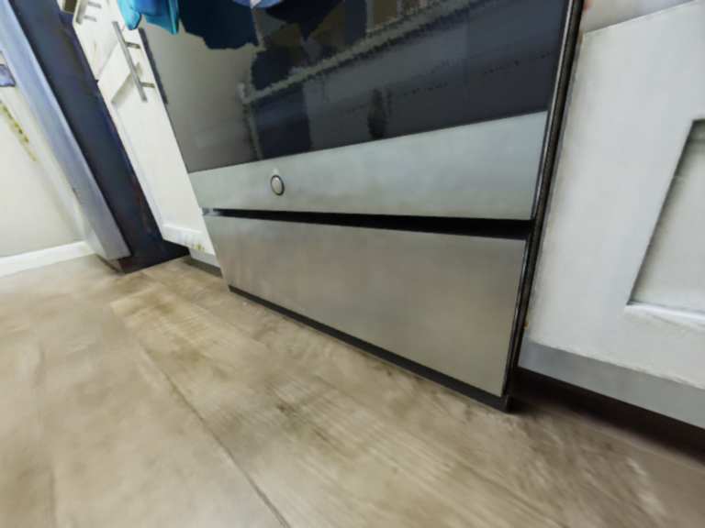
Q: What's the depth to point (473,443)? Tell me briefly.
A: I'd estimate 30.4 cm.
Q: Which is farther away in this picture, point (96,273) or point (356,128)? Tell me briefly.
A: Point (96,273) is more distant.
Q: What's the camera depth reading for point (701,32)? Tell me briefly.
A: 15.6 cm.
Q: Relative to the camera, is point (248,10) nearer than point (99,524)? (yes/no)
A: No
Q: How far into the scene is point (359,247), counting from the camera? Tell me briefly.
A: Close to 37.4 cm.
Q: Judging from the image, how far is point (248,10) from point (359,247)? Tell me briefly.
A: I get 36.1 cm.
